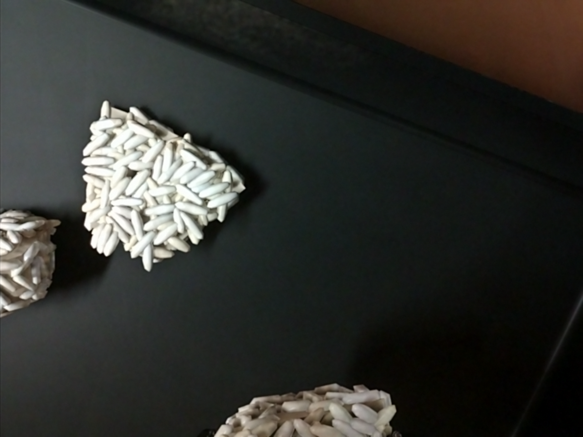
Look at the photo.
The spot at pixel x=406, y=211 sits twelve centimetres from the camera.
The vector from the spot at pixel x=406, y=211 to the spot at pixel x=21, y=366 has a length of nine centimetres.
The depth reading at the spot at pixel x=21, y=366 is thirteen centimetres.
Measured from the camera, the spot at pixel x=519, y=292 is thirteen centimetres away.
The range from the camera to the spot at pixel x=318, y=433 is eight centimetres.
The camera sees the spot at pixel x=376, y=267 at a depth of thirteen centimetres.
